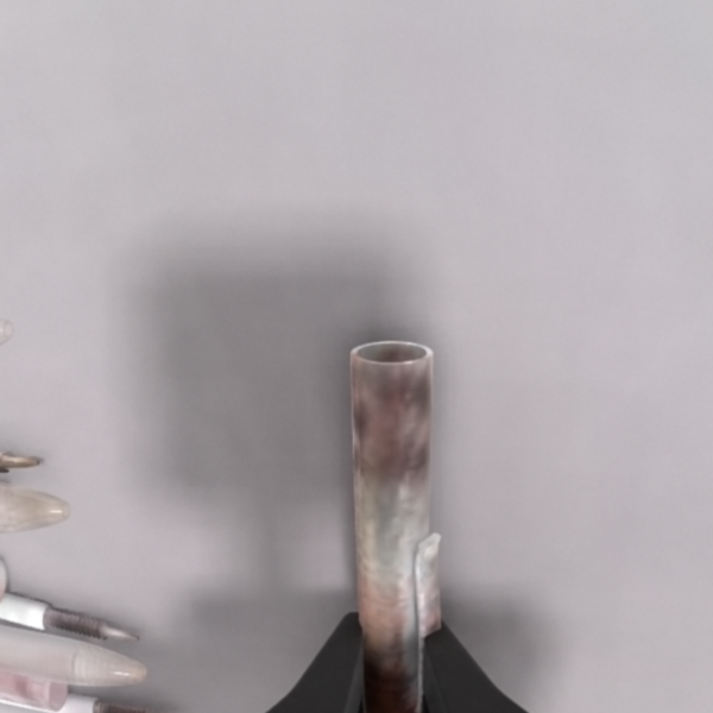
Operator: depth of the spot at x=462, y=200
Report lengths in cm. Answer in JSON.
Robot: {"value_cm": 9.5}
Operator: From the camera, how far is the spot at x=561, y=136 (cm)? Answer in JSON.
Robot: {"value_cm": 9.1}
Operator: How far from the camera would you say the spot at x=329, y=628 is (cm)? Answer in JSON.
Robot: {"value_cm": 12.0}
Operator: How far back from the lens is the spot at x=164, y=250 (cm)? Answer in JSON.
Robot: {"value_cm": 9.9}
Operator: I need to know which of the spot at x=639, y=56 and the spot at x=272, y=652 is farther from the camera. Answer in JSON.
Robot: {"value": "spot at x=272, y=652"}
